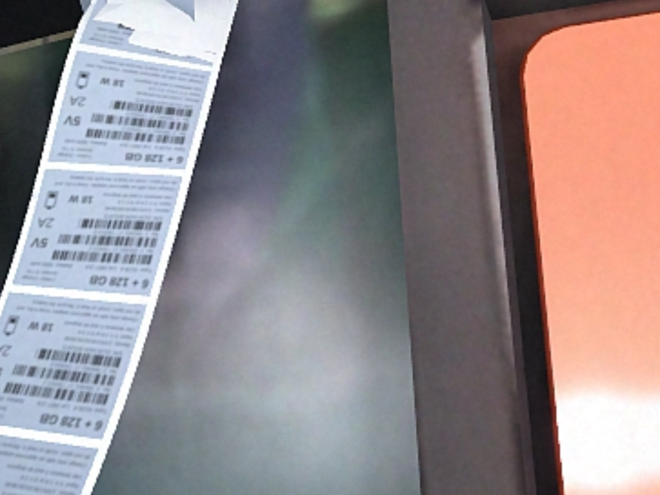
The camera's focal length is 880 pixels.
### Tell me the distance between the camera and the spot at pixel (422, 397). (Unit: centimetres)
17.6

### How far does the spot at pixel (557, 450) lie from the point of view of this shot (centimetres)?
17.8

### is the spot at pixel (524, 286) behind the spot at pixel (64, 8) depth-wise
(yes/no)
No.

